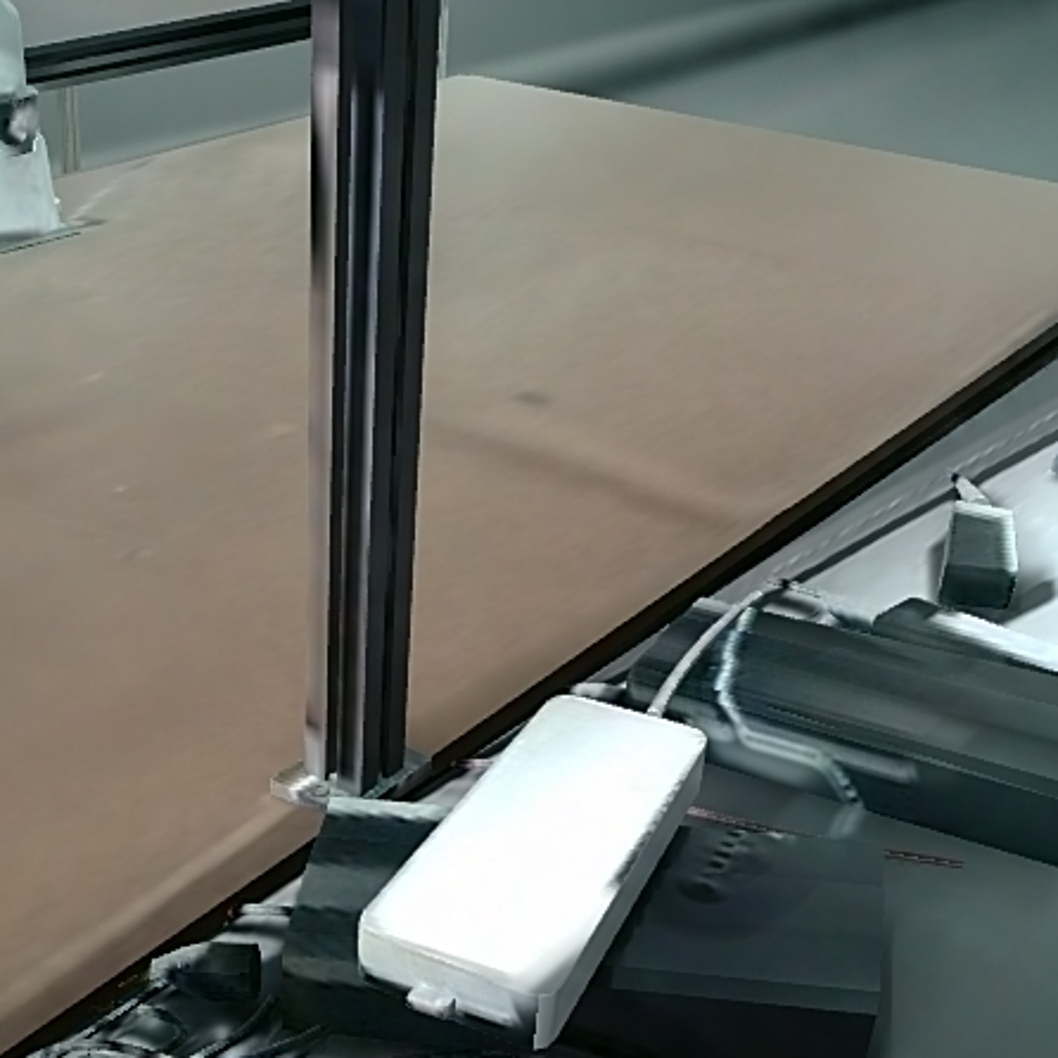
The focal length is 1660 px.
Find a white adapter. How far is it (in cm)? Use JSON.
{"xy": [447, 950], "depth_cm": 66.3}
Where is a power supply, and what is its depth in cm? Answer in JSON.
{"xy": [909, 700], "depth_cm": 89.7}
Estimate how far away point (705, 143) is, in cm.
219.2
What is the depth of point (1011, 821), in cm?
85.4
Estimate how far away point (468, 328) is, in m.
1.56
